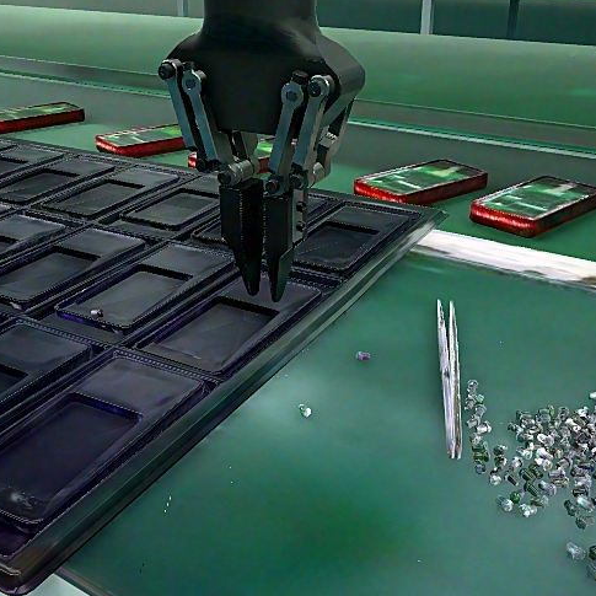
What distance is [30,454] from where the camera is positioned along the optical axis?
323 millimetres

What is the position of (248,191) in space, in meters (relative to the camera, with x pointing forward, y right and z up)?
(0.369, -0.024, 0.052)

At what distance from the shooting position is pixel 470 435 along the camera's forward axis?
330mm

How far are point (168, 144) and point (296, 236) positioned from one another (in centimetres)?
48.9

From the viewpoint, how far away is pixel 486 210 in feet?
2.003

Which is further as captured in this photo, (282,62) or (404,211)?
(404,211)

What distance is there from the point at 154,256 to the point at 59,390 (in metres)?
0.160

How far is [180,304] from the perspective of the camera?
43.8 cm

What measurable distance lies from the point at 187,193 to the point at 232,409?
316 mm

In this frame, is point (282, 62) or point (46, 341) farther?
point (46, 341)

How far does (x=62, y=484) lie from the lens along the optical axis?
0.305m

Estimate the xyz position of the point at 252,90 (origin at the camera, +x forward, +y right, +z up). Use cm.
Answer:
(33.7, -2.0, 9.2)

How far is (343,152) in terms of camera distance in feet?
2.706

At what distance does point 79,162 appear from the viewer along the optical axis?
0.697 metres

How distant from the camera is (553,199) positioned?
0.634m

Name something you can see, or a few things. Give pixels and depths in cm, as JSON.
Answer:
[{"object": "silver tweezers", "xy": [450, 380], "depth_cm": 36.1}, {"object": "flat rectangular block", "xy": [6, 123], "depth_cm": 89.8}, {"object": "black tray", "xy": [7, 552], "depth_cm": 27.2}]

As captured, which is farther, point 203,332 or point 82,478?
point 203,332

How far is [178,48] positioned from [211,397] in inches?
6.31
